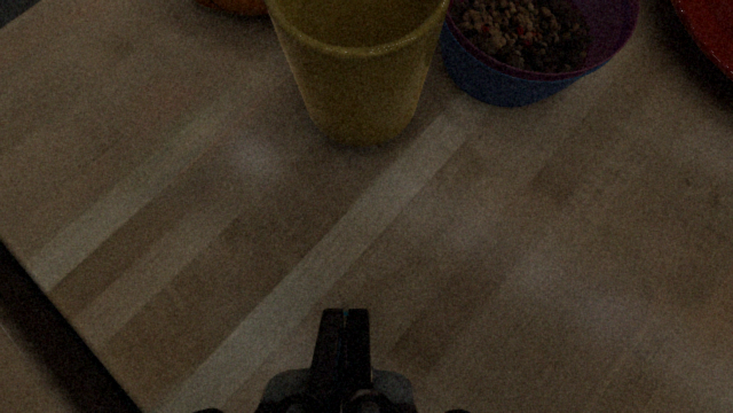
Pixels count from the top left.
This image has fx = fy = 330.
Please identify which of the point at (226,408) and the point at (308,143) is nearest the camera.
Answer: The point at (226,408).
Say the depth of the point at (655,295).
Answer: 212 mm.
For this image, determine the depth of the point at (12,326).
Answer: 210 mm.
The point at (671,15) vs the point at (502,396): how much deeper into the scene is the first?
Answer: 68 mm.
